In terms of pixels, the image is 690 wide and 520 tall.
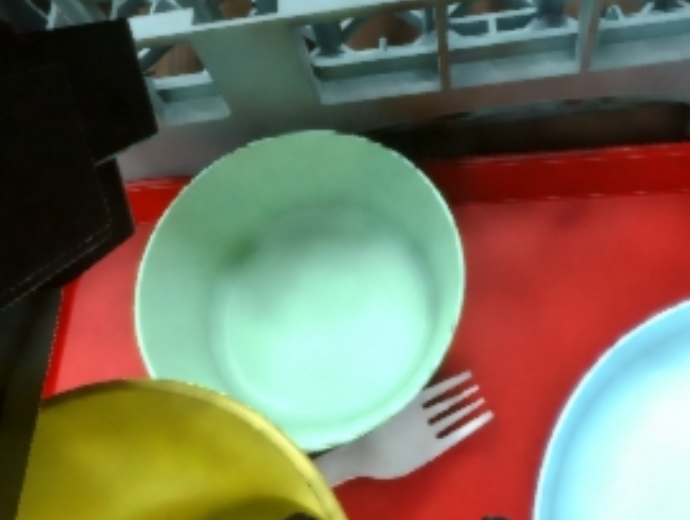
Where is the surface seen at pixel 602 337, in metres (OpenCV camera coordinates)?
(0.102, 0.030, 0.246)

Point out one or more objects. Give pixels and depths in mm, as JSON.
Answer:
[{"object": "green bowl", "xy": [345, 276], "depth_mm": 272}, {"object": "white fork", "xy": [373, 455], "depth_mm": 245}]

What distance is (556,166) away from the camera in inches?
10.25

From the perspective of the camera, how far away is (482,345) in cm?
25.4

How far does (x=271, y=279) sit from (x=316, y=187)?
4.4cm

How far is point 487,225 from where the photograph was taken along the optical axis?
271 mm

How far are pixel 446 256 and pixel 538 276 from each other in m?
0.050

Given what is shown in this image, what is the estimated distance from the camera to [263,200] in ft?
0.897

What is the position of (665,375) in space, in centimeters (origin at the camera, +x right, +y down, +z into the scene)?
(12.1, 4.2, 23.3)

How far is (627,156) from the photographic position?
254 mm

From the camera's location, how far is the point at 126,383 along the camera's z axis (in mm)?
102

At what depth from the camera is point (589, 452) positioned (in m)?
0.230

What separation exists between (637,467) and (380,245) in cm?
12.9

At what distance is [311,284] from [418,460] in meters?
0.084

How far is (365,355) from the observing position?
0.850 ft
